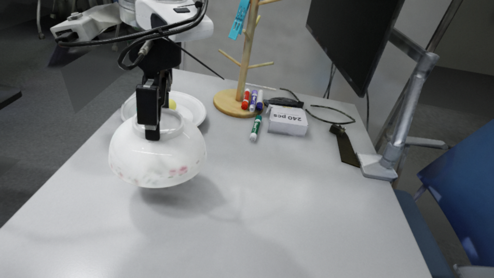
Would a 66 mm slot accommodate the white cardboard box seen at (293,127) widthwise?
Answer: no
Estimate the camera's range to the white cardboard box seen at (293,127). Answer in millimetres.
Answer: Its depth is about 796 mm.
Who's closer to the camera, the green marker seen at (253,137) or the wooden stand seen at (232,102)?
Answer: It's the green marker.
